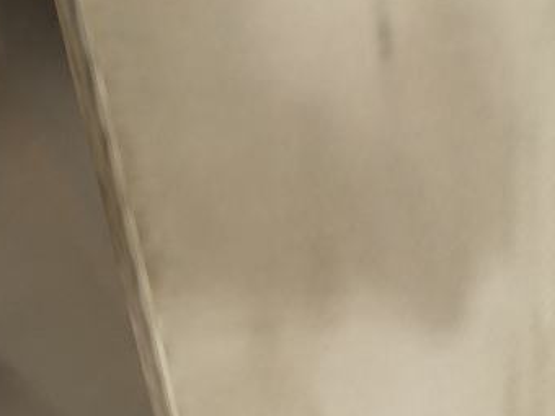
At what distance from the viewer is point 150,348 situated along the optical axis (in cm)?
10.8

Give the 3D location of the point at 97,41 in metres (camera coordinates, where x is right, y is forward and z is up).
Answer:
(-0.022, 0.091, 0.020)

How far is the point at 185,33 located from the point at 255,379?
54 mm

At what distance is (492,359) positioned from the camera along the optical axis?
0.134m

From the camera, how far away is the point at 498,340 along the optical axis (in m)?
0.134

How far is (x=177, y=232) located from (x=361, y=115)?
35 mm

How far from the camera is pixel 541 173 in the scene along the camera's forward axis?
5.11 inches

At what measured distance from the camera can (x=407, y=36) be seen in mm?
110

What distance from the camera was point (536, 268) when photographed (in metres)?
0.135

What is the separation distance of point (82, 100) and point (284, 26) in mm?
31

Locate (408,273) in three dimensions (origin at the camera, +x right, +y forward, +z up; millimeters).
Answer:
(24, 120, -12)

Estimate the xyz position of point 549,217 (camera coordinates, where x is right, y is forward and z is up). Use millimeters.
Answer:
(56, 133, -2)

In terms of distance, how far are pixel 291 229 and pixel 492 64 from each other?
0.047 metres

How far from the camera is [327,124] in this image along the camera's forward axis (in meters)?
0.107

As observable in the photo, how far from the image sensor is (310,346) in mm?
114

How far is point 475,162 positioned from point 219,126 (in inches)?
1.94

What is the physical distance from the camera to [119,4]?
92mm

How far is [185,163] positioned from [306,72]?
2.3cm
